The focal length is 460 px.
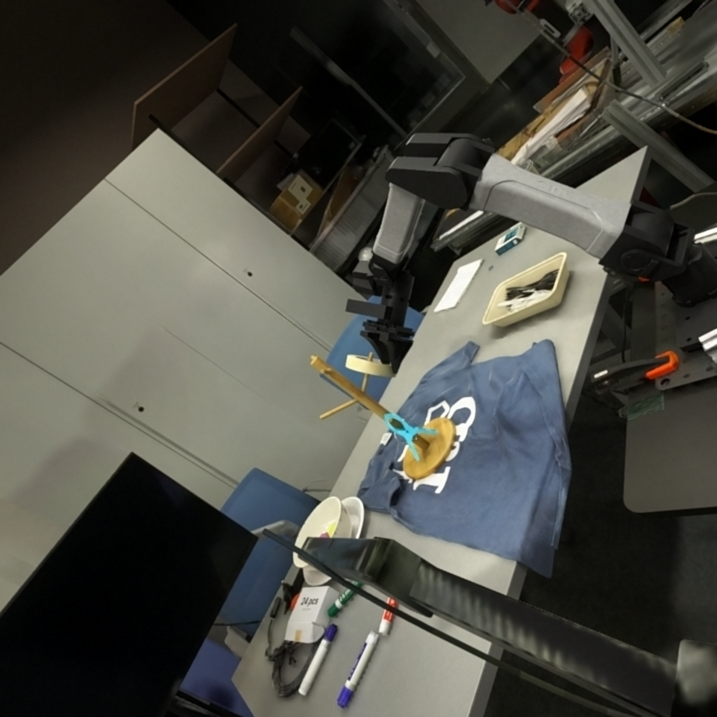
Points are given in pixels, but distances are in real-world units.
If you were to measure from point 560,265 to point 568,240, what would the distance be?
0.489 m

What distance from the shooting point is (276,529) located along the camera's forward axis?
1270mm

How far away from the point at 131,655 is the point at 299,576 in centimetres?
40.6

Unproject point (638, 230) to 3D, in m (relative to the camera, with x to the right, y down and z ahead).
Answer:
(0.352, -0.162, 0.582)

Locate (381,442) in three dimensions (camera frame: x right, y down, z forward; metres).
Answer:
(0.065, 0.232, 1.284)

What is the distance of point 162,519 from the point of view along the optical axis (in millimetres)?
1024

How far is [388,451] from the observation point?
123.7cm

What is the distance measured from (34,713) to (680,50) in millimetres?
2266

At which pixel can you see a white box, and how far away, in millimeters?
[300,629], 983 millimeters

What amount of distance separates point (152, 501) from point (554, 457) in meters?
0.835

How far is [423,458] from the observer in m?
1.054

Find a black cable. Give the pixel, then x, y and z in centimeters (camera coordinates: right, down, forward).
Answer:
[288,690], at (-13.8, 65.7, 91.8)

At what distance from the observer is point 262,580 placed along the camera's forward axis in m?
1.608

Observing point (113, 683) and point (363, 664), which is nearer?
point (363, 664)

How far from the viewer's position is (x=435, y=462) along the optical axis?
1.004 metres

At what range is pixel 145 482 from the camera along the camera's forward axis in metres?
1.027

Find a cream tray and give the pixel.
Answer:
(493, 314)

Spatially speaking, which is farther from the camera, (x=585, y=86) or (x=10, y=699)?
(x=585, y=86)

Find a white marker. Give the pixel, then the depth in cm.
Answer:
[313,669], 89.1 cm

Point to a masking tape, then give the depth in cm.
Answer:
[353,362], 97.7 cm

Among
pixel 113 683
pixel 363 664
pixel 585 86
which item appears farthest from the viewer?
pixel 585 86

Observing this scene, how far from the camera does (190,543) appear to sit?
3.423 feet
